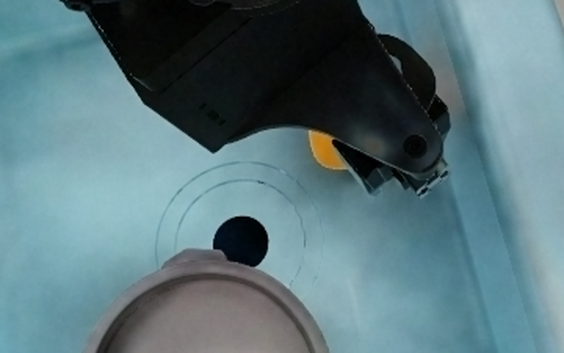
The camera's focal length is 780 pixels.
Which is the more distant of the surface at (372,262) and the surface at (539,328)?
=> the surface at (372,262)
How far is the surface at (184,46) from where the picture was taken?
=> 0.147 m
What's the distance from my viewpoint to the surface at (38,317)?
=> 0.258 m
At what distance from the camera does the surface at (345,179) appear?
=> 0.265 m
